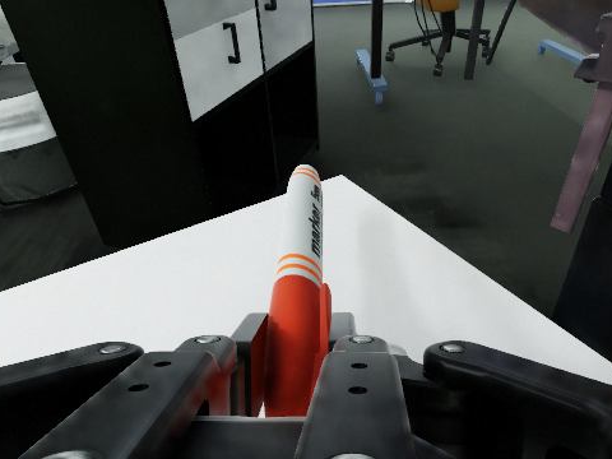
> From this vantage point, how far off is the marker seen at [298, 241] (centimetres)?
16.3
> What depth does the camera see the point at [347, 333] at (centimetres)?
10.9
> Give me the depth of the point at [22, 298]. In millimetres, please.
216
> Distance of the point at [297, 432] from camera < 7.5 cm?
yes
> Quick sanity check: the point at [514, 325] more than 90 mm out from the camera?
yes
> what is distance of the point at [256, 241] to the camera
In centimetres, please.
24.0
